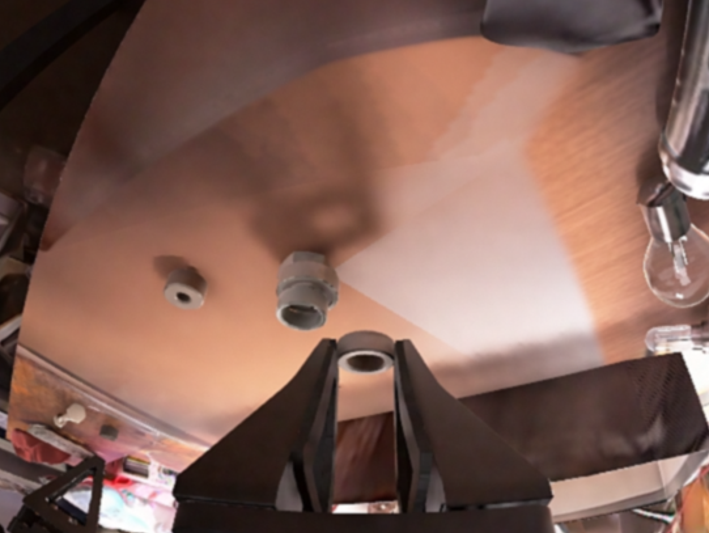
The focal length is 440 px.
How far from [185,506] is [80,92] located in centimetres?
115.0

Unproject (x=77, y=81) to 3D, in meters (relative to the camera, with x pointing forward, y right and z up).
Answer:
(0.868, -0.669, 0.460)

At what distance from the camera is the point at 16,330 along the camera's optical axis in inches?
41.55

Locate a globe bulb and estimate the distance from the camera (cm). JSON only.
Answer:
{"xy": [691, 254], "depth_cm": 11.2}

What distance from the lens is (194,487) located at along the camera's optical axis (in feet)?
0.23

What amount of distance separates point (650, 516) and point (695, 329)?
0.47 meters

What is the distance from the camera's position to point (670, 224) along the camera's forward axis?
11.0 cm

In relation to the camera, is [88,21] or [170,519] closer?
[170,519]

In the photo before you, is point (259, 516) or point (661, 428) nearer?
point (259, 516)

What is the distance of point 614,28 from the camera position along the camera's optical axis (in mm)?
66

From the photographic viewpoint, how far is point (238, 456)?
0.08m

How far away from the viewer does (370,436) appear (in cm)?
25.6

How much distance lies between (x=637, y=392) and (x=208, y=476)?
211mm

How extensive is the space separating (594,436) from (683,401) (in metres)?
0.05

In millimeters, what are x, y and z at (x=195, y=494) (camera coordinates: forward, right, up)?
(69, -30, -41)

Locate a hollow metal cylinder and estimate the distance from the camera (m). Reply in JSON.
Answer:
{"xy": [327, 286], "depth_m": 0.145}

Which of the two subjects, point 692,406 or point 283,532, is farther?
point 692,406

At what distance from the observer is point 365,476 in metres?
0.24

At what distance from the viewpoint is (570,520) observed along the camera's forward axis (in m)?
0.35
